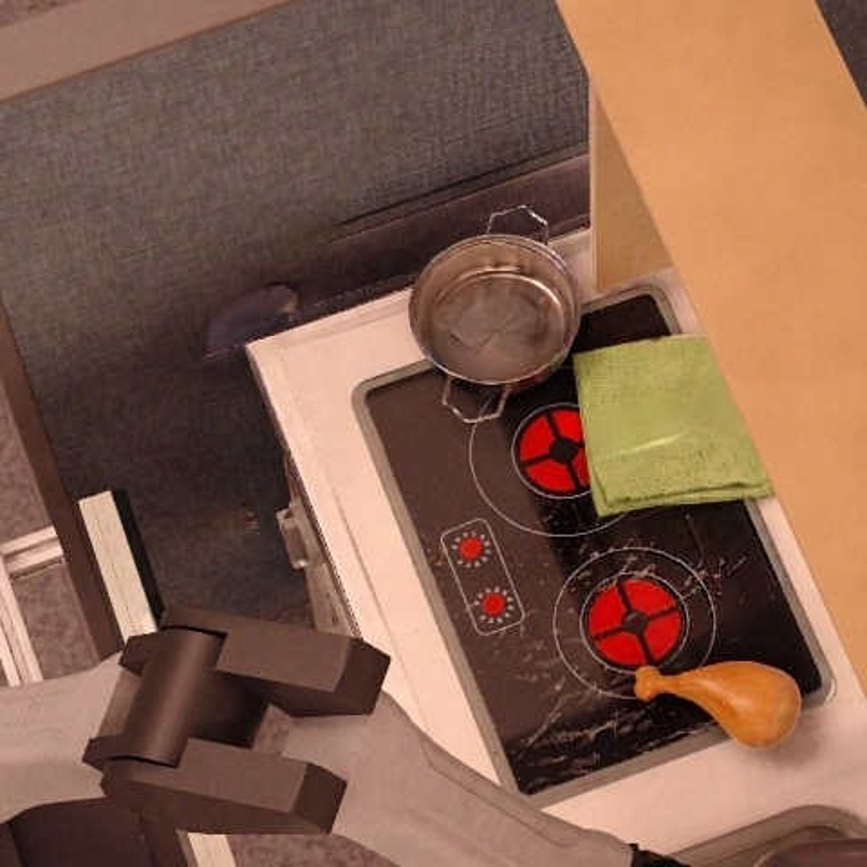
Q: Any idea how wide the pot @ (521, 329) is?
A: about 0.3 feet
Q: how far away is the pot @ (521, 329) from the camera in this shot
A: about 7.1 feet
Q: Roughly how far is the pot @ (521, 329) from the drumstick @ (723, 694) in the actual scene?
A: about 0.9 feet
